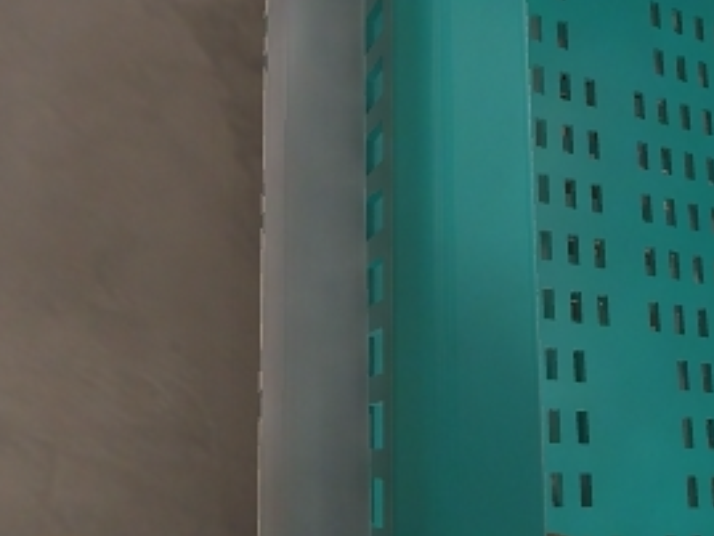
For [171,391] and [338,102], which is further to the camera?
[171,391]

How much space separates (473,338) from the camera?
0.078 m

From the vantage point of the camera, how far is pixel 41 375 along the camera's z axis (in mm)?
187

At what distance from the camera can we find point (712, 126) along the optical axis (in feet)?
0.871

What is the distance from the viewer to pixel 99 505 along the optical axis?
18.6 centimetres

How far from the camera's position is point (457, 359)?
0.077 meters

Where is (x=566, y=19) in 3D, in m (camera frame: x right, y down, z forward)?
(0.058, -0.069, 0.244)

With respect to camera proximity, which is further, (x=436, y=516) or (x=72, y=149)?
(x=72, y=149)

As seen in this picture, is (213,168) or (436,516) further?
(213,168)

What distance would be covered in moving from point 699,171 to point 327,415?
194 mm

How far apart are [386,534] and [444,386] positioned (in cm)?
4.7

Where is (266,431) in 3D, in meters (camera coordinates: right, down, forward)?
(-0.011, 0.019, 0.100)

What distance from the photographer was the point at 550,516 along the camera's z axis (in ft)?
0.681

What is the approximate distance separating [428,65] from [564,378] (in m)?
0.150

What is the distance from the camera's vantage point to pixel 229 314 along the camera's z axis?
21.2cm

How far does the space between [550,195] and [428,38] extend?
5.94 inches

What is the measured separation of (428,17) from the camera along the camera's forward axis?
8.4 cm
